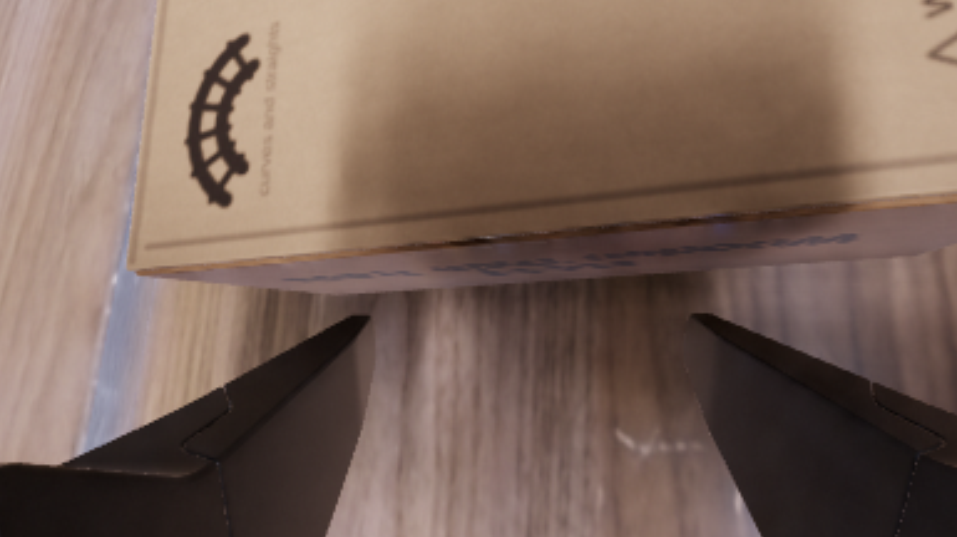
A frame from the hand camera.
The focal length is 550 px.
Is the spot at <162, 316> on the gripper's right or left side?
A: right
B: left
B
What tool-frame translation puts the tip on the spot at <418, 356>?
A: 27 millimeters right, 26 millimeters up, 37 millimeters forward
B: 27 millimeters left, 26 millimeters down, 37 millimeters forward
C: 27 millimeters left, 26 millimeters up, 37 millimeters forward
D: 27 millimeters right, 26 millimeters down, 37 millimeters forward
B
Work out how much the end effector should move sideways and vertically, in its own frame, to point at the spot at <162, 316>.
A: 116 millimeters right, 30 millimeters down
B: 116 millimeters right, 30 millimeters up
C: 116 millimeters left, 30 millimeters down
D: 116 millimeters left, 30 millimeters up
C
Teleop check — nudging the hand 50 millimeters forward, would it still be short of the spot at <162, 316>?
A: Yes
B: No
A
